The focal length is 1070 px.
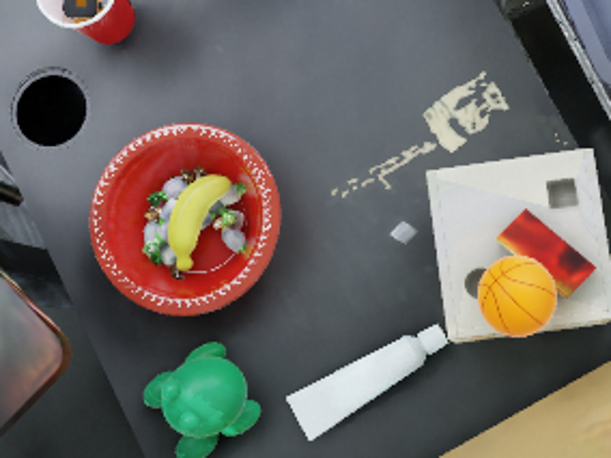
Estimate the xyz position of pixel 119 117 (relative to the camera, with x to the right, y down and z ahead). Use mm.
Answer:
(-181, -110, 1075)

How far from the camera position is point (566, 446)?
0.860 metres

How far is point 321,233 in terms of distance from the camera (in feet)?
3.352

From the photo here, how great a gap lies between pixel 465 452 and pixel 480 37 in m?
0.390

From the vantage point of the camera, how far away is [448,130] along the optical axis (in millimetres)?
1011

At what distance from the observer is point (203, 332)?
1031 millimetres

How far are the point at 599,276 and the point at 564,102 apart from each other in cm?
93.0

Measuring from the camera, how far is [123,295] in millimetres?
1051

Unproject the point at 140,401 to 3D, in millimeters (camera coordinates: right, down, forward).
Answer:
(-154, 162, 1034)

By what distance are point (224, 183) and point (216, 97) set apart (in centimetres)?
9.6

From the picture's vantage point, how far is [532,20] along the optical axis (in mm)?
1748

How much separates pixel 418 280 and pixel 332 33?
0.256m

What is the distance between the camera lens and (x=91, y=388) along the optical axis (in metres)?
1.811

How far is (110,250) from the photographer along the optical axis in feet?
3.312
